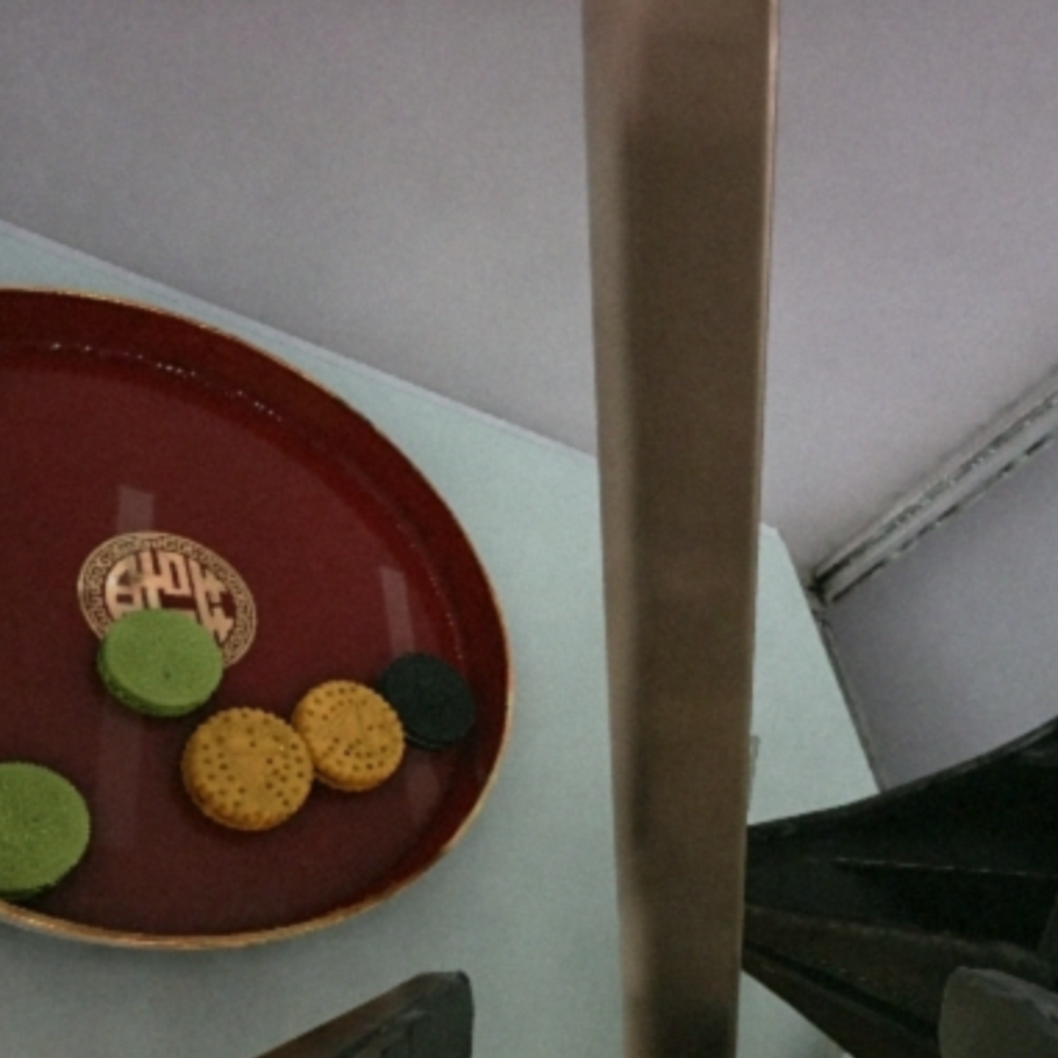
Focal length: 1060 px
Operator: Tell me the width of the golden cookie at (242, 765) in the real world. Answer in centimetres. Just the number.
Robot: 4.7
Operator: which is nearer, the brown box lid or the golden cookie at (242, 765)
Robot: brown box lid
